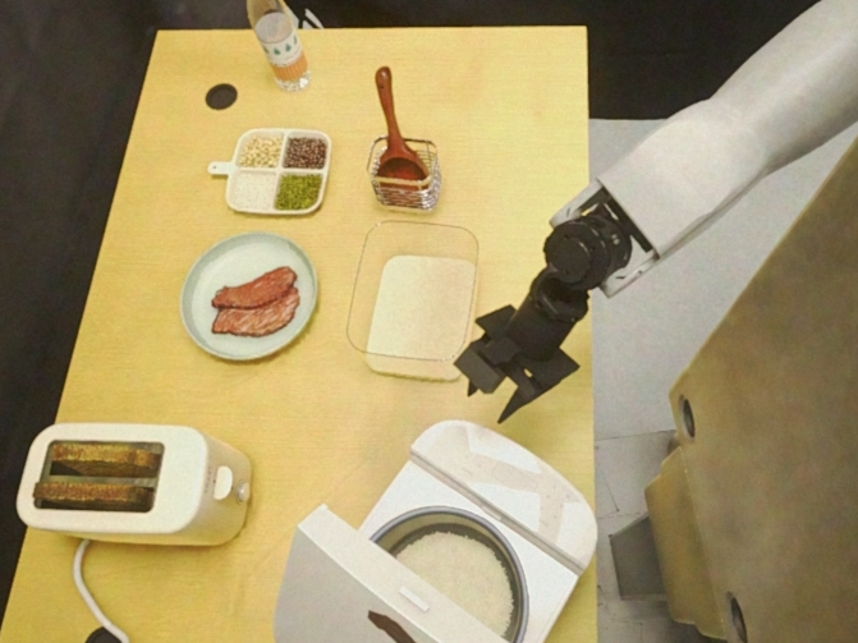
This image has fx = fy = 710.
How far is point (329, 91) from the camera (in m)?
1.242
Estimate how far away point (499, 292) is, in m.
1.081
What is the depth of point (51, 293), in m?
1.154
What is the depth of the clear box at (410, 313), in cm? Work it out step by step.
True size ≈ 21.8 cm
Opposite edges: (403, 375), (422, 222)
Apparent size = sqrt((422 - 403)^2 + (375 - 222)^2) = 154 px
Depth = focal length * true size / apparent size = 710 * 21.8 / 154 = 100.5 cm
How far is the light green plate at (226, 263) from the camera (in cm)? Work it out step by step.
True size ≈ 20.7 cm
Opposite edges: (180, 295), (316, 295)
Apparent size = 316 - 180 = 136 px
Depth = focal length * true size / apparent size = 710 * 20.7 / 136 = 108.1 cm
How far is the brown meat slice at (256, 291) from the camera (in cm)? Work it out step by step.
True size ≈ 13.4 cm
Opposite edges: (212, 307), (297, 278)
Apparent size = sqrt((297 - 212)^2 + (307 - 278)^2) = 90 px
Depth = focal length * true size / apparent size = 710 * 13.4 / 90 = 105.7 cm
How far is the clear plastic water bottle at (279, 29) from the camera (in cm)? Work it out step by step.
True size ≈ 6.2 cm
Opposite edges: (257, 38), (293, 25)
Apparent size = sqrt((293 - 257)^2 + (38 - 25)^2) = 38 px
Depth = focal length * true size / apparent size = 710 * 6.2 / 38 = 115.8 cm
